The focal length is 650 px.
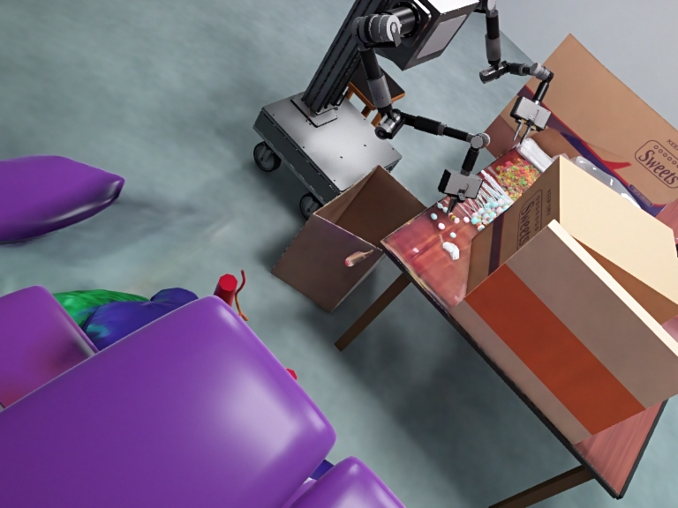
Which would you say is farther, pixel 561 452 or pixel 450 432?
pixel 561 452

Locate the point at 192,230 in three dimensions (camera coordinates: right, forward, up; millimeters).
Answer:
(-643, 2859, 102)

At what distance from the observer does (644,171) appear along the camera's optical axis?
3.03 m

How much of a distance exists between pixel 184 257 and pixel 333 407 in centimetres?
88.5

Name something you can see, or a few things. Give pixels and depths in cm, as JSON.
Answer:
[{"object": "cardboard box", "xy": [579, 317], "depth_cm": 202.7}]

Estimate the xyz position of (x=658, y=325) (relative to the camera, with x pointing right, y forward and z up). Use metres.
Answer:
(0.939, 1.924, -0.212)

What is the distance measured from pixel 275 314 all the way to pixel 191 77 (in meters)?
1.42

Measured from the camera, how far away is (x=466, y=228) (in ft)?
8.75

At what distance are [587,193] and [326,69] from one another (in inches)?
51.15

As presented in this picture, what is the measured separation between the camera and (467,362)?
10.344ft

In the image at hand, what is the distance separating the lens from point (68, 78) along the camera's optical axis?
3.03 m

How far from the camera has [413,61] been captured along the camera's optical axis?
255.8 cm

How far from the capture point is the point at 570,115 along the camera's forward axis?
10.122ft

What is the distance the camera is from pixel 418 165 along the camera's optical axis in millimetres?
3864

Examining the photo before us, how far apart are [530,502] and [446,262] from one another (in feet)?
3.23

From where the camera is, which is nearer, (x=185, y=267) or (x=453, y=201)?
(x=453, y=201)

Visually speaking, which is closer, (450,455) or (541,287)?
(541,287)

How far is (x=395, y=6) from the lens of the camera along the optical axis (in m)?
2.40
